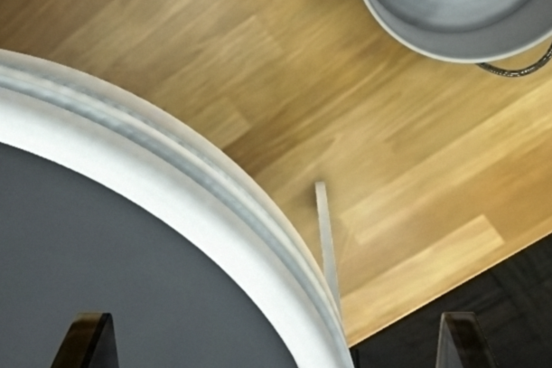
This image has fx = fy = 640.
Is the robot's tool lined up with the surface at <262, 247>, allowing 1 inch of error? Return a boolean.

True

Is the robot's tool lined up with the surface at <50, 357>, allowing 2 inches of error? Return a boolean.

False

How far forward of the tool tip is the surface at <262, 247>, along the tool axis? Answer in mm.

51 millimeters

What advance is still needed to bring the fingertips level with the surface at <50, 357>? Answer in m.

0.059 meters

